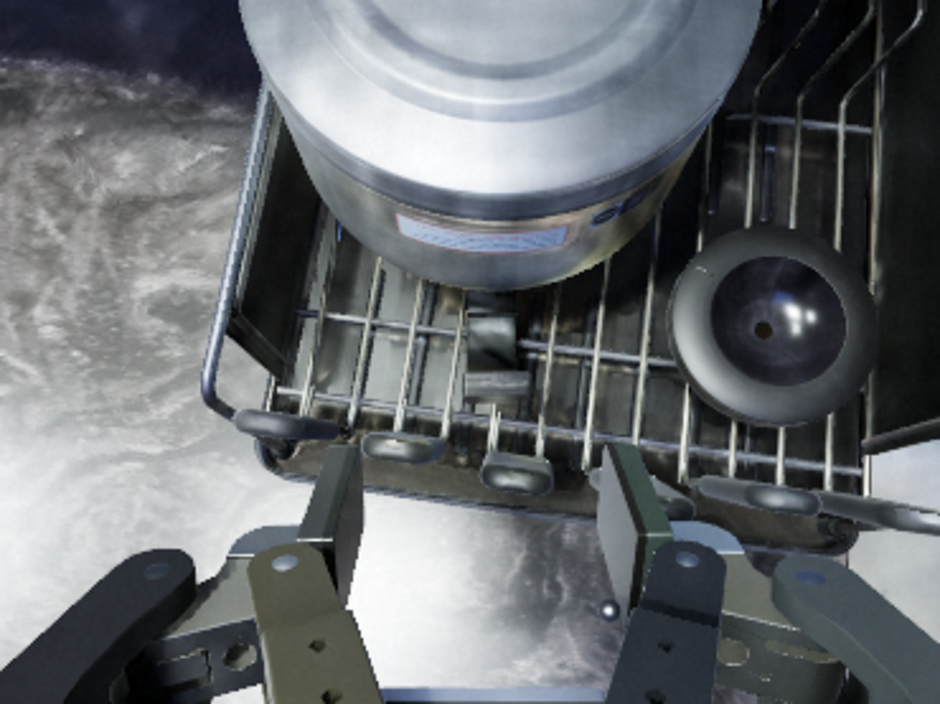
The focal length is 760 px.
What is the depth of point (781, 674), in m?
0.118
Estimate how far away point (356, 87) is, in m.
0.223
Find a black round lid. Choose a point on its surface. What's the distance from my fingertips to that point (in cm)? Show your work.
Where the fingertips would meet: pixel (480, 476), depth ≈ 17.2 cm
Black round lid: pixel (773, 346), depth ≈ 34.5 cm
Forward = object depth − fingertip depth = 34.5 − 17.2 = 17.3 cm
Right of the fingertips ≈ 13.5 cm
Down from the fingertips ≈ -3.6 cm
Total distance = √(forward² + right² + down²) = √(17.3² + 13.5² + (-3.6)²) = 22.2 cm
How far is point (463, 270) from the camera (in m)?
0.282
